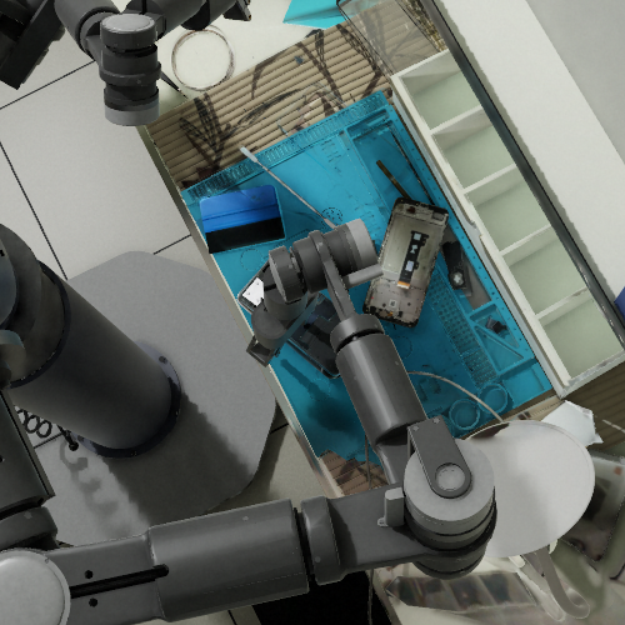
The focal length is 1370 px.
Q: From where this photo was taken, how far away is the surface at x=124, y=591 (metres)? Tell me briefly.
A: About 1.16 m.
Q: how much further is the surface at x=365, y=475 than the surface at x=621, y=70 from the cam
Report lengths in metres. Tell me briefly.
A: 0.31 m.
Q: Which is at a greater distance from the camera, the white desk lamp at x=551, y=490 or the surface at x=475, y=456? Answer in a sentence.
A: The white desk lamp at x=551, y=490 is more distant.
